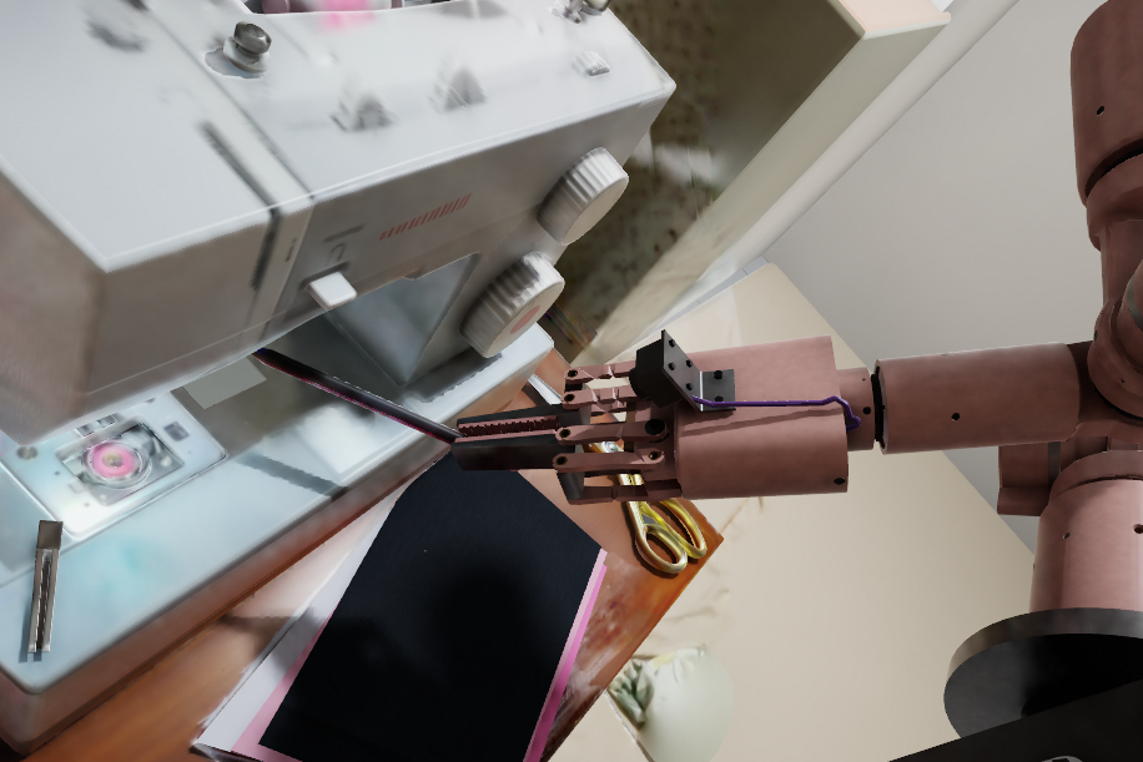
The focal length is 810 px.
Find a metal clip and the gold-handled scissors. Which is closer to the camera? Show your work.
Metal clip: pixel (38, 639), depth: about 33.3 cm
Gold-handled scissors: pixel (665, 534), depth: about 69.2 cm
Comparison: 33.3 < 69.2
Closer to the camera: metal clip
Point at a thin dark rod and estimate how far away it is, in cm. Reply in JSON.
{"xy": [388, 408], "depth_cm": 42.6}
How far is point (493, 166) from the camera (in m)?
0.358
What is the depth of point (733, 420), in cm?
39.4
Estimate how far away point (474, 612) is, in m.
0.549
